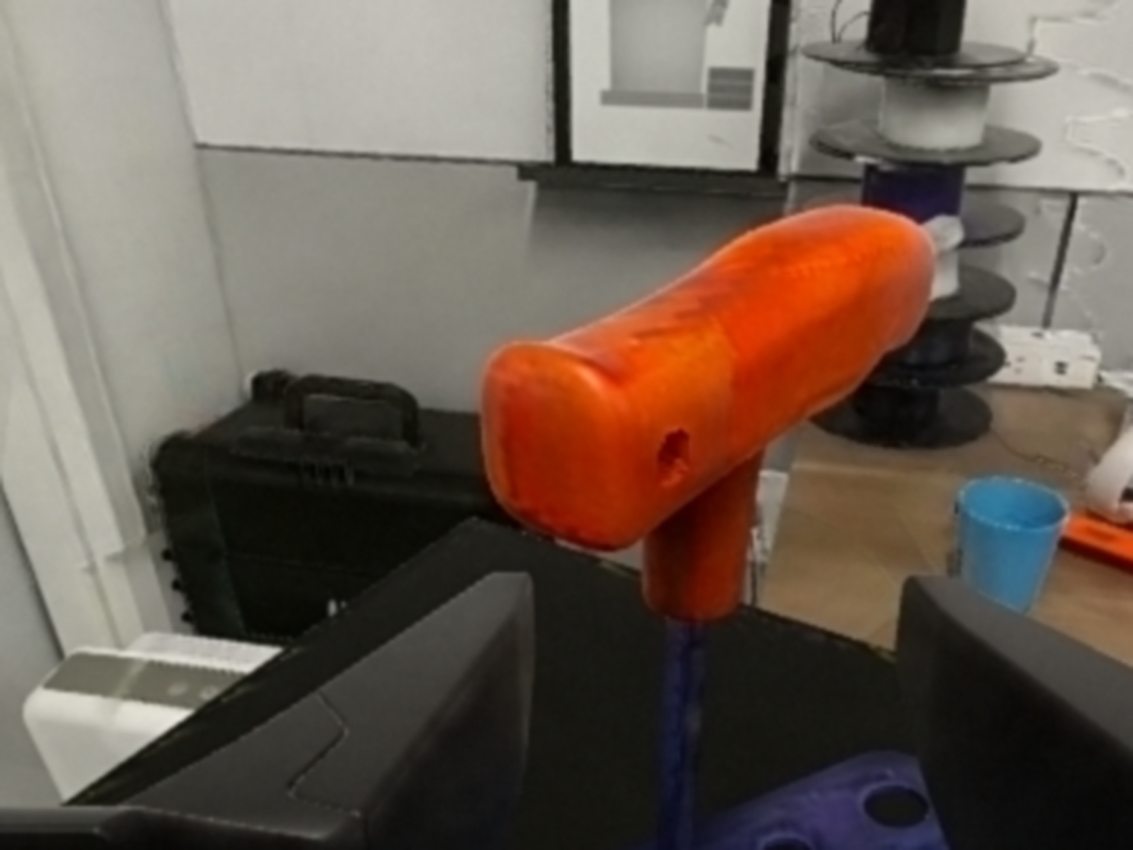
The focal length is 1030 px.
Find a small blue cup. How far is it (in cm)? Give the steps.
Position in the image: (985, 556)
Edges: (957, 519), (1050, 556)
Span in the image = sqrt((1050 - 957)^2 + (556 - 519)^2) = 100 px
Actual span ≈ 6.9 cm
Distance from the camera = focal length * actual span / span in the image = 1030 * 6.9 / 100 = 71.1 cm
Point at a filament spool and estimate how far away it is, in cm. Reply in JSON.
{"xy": [903, 27], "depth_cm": 89.4}
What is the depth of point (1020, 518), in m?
0.79
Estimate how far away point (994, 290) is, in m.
1.00
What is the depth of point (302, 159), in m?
1.33
